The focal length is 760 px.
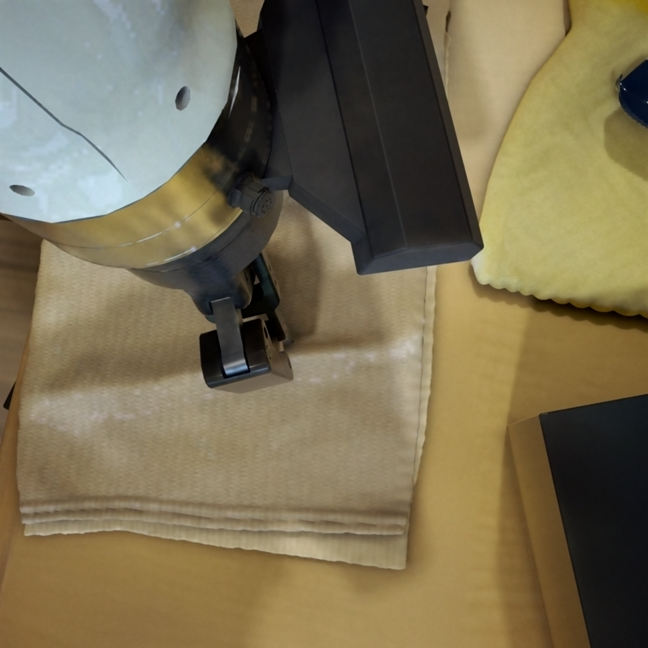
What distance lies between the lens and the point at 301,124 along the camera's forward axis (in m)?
0.24

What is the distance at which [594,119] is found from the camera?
1.327 feet

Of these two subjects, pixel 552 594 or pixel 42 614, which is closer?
pixel 552 594

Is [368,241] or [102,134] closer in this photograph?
[102,134]

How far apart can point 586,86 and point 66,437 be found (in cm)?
33.6

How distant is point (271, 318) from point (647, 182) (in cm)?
20.9

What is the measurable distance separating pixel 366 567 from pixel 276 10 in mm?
269

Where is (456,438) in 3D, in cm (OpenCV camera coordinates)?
(6.9, 5.9, 39.5)

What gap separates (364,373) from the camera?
39.5 centimetres

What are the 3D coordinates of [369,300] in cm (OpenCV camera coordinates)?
(2.4, -1.2, 40.4)

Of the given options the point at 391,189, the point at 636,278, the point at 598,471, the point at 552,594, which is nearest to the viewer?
the point at 391,189

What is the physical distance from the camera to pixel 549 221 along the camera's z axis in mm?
397

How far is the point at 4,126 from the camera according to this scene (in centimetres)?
14.2

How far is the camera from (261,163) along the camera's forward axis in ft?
0.76

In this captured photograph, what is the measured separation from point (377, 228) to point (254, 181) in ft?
0.13

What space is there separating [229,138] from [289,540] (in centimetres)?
24.8

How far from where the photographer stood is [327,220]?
23.8 centimetres

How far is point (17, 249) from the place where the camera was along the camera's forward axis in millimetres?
1289

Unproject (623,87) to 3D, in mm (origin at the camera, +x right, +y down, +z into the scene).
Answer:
(153, -120, 389)

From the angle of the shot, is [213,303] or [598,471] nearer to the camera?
[598,471]

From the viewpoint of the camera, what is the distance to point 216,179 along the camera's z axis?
0.681ft

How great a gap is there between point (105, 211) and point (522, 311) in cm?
26.7

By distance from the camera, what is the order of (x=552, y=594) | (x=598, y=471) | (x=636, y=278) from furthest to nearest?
(x=636, y=278), (x=552, y=594), (x=598, y=471)
